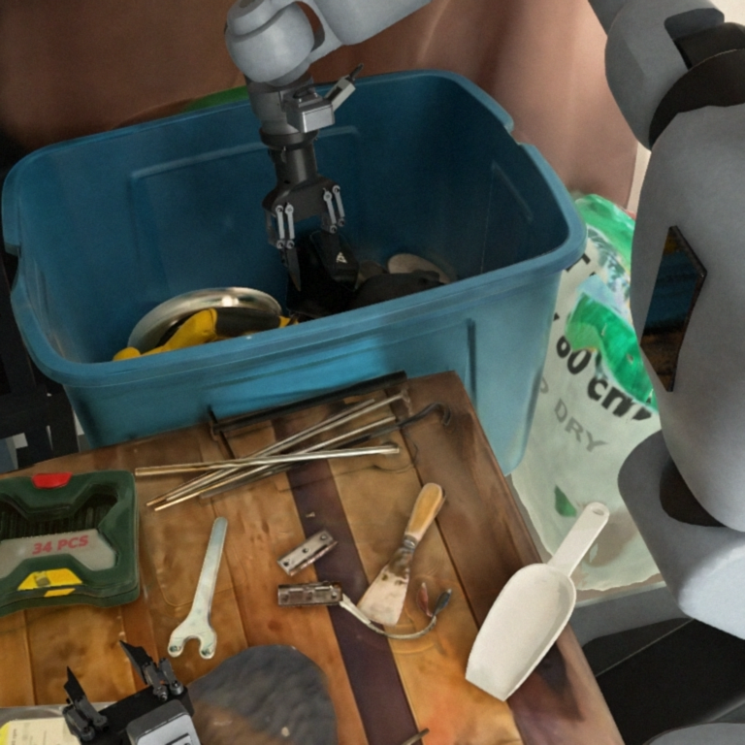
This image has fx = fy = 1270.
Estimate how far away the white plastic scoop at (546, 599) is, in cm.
127.0
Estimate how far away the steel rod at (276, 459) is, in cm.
139.5
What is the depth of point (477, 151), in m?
1.774
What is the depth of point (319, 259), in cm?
183.5
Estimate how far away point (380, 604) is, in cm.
129.5
